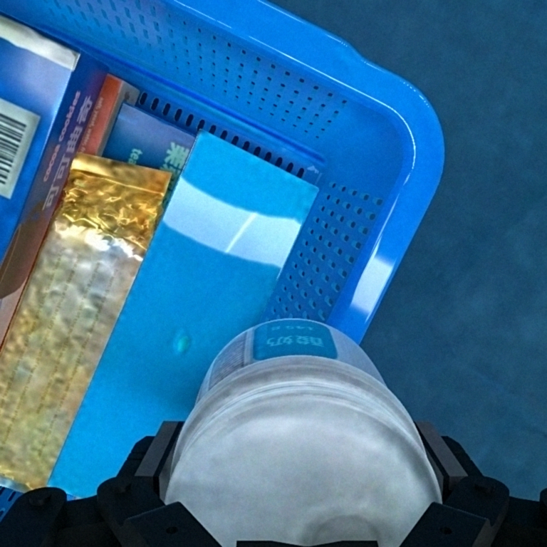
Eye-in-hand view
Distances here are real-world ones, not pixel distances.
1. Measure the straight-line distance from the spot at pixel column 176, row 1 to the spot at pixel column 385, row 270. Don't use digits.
one hundred fifty-one millimetres
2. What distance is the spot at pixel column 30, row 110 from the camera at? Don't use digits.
two hundred sixty-six millimetres
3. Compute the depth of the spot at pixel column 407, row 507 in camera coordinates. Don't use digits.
one hundred forty-six millimetres
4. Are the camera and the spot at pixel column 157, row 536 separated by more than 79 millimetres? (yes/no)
yes
